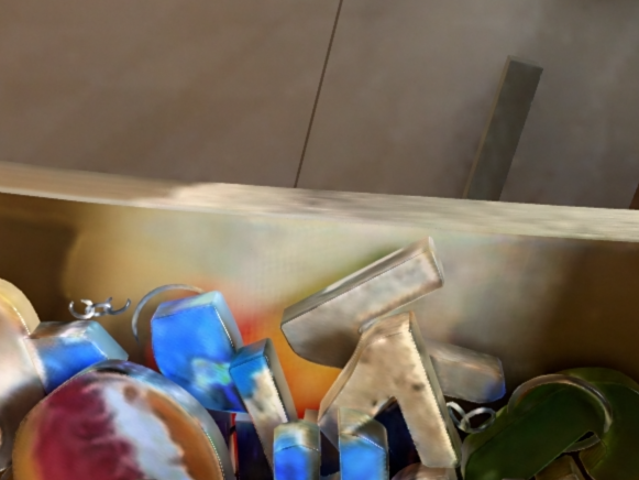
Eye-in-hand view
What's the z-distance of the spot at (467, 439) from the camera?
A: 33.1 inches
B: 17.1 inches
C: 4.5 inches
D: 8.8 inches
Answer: D
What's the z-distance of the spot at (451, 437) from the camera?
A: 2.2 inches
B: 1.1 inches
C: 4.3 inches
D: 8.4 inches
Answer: D
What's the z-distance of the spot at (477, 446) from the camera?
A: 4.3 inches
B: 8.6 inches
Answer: B
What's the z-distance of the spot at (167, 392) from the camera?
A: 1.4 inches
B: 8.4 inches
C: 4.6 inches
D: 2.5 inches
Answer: B
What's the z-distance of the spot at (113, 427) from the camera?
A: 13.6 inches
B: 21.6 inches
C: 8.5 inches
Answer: C
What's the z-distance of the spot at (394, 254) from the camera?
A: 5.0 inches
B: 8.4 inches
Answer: B
